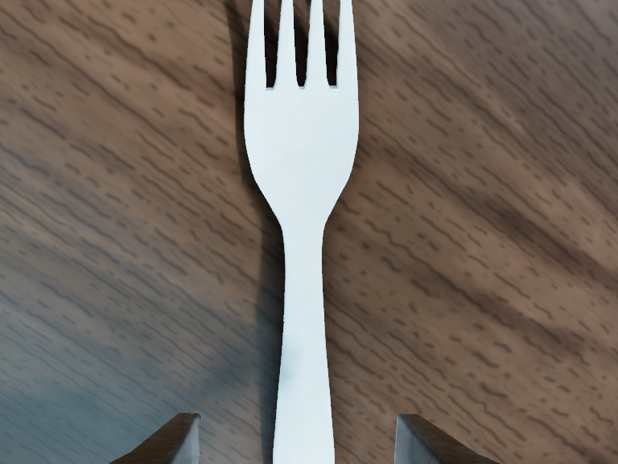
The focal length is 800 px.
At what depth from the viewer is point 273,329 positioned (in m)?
0.22

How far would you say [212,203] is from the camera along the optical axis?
0.669ft

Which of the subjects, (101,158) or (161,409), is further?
(161,409)

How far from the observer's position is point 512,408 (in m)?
0.24

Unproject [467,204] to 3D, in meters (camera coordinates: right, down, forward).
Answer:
(0.040, -0.007, 0.207)

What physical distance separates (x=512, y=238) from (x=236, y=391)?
0.293 ft

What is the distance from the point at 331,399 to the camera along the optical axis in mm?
236

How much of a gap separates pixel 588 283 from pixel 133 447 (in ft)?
0.46

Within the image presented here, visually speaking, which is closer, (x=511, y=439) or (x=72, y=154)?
(x=72, y=154)

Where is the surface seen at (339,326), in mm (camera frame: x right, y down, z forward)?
(8, 26, 224)

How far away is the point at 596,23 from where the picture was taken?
18.6 centimetres

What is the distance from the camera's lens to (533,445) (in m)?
0.25

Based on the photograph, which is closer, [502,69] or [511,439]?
[502,69]

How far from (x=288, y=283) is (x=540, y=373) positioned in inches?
3.24

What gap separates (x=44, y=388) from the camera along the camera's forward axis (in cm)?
23.1

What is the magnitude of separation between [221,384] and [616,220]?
116mm

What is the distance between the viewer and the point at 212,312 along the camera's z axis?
0.723ft
